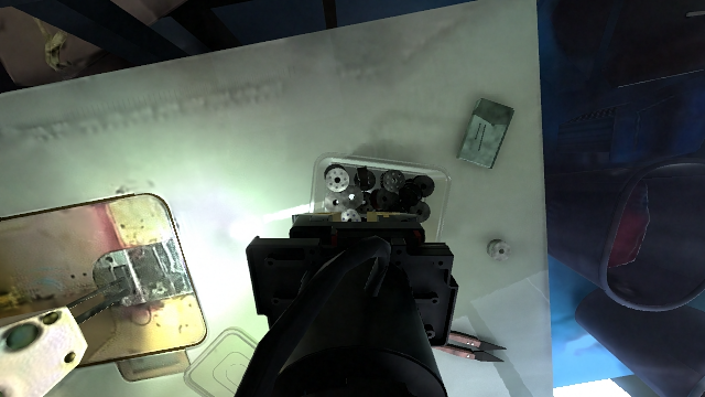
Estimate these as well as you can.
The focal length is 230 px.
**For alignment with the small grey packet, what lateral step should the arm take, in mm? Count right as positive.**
133

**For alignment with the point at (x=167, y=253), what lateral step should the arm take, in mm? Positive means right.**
-194

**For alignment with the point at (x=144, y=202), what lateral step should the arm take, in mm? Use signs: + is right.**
-211

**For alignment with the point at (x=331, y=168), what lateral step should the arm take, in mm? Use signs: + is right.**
-21

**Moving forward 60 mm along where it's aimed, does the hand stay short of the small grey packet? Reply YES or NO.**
NO

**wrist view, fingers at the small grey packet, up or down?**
up

